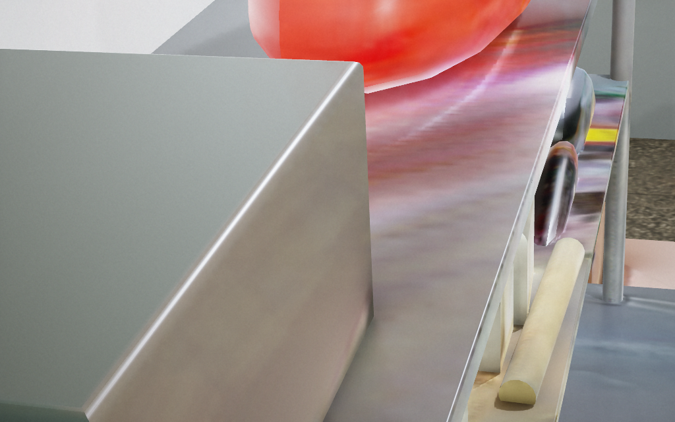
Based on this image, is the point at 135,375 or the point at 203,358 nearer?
the point at 135,375

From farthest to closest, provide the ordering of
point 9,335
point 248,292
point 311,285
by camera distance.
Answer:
point 311,285
point 248,292
point 9,335

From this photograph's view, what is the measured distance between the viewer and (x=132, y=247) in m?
0.428

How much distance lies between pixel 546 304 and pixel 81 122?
67.0 centimetres

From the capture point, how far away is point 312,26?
2.654 feet

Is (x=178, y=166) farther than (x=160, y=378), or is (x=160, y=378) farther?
(x=178, y=166)

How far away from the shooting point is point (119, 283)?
1.332 feet

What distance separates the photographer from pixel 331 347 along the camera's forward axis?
56.4 centimetres

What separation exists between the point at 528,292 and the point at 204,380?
769 mm

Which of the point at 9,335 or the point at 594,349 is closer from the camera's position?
the point at 9,335

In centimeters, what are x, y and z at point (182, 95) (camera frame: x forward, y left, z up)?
(55.3, 6.2, 4.6)

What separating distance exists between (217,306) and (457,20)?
45.8 centimetres

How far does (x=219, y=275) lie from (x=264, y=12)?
42.9 centimetres

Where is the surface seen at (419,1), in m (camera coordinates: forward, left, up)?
(0.821, -0.049, 0.125)

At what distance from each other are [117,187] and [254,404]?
3.44 inches

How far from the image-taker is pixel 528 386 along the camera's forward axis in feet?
3.380

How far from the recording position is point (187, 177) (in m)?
0.476

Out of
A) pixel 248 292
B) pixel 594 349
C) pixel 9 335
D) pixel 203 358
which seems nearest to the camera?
pixel 9 335

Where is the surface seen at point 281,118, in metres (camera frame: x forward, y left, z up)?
(0.525, 0.021, 0.035)

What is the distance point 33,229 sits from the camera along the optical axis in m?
0.444

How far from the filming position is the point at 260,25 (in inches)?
33.03

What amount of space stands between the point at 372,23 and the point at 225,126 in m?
0.307

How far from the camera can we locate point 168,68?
586 mm
